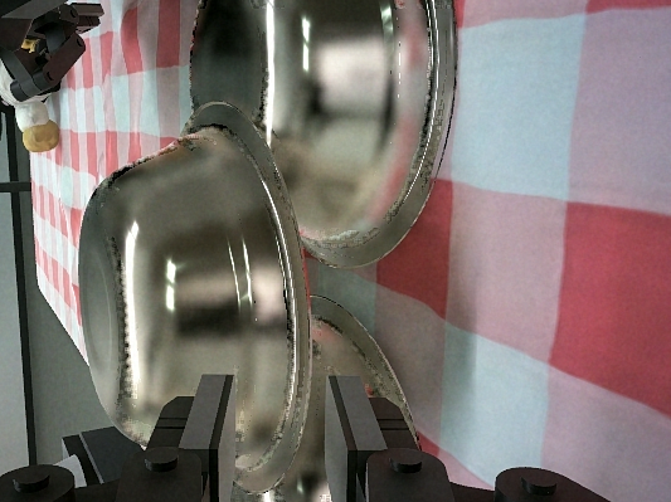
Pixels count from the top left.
Which gripper-frame move puts the fingers right at the steel bowl at column 179, row 315? No need to be exact. Use a full sentence.
Expressed in the hand's own frame, the displacement to the steel bowl at column 179, row 315 is 1 inch to the left, 0 inches up and 2 inches forward.
How far off is the surface at column 455, row 442 from the fingertips in each gripper direction? No need to be exact. Use a full sentence.
Getting the fingertips onto the surface at column 455, row 442 requires moving 2 inches to the right, 1 inch down and 2 inches forward.
the depth at the surface at column 161, row 180? No need to be exact. Use a full sentence.
In camera coordinates, the surface at column 161, row 180 has a depth of 9 inches.
